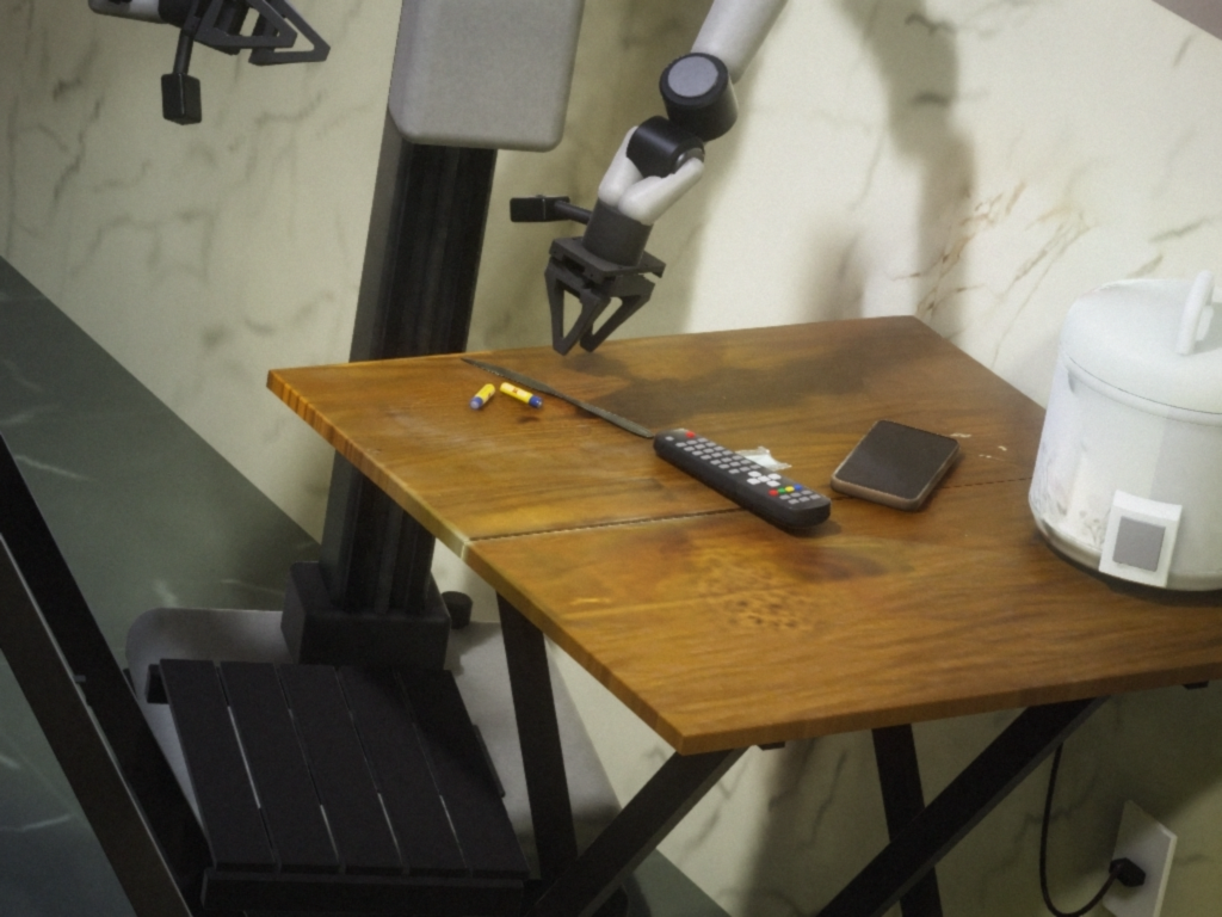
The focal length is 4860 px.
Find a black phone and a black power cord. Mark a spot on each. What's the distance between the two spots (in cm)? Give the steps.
Black phone: at (888, 472), depth ≈ 444.5 cm
Black power cord: at (1124, 872), depth ≈ 461.7 cm
Gap across the image ≈ 44.7 cm
Depth gap = 461.7 - 444.5 = 17.2 cm
Distance = √(gap across the image² + depth gap²) = √(44.7² + 17.2²) = 47.9 cm
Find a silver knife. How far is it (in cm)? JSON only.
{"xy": [513, 376], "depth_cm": 453.5}
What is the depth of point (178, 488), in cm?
602.2
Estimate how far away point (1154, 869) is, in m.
4.612
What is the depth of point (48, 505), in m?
5.919
